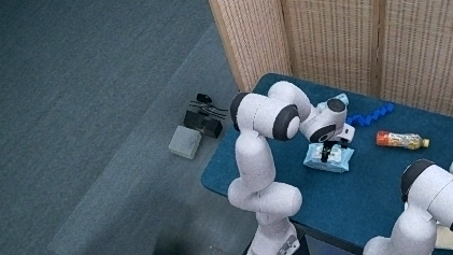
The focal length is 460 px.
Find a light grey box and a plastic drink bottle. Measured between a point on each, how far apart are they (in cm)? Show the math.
Light grey box: pixel (185, 138), depth ≈ 306.2 cm
Plastic drink bottle: pixel (396, 139), depth ≈ 191.7 cm
Gap across the image ≈ 108.9 cm
Depth gap = 306.2 - 191.7 = 114.5 cm
Straight-line distance = √(gap across the image² + depth gap²) = √(108.9² + 114.5²) = 158.0 cm
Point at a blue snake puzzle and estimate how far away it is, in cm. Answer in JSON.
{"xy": [369, 119], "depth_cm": 202.7}
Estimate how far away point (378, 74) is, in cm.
253.6
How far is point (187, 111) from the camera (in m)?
3.157
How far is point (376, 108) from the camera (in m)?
2.085
